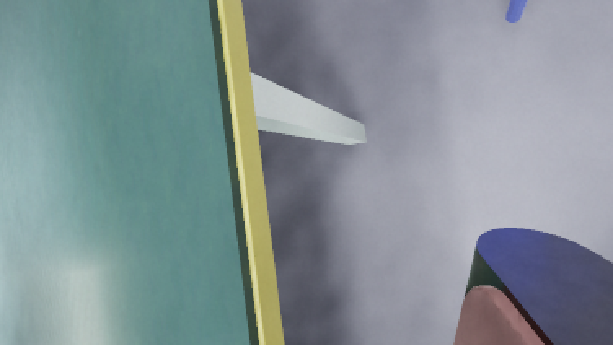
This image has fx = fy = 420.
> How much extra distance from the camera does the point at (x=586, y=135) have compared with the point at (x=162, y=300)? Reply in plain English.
About 24.1in further away.
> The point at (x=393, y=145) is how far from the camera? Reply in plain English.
It's about 39.1in away.
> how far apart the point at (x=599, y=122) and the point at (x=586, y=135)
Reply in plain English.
About 1.2in apart.
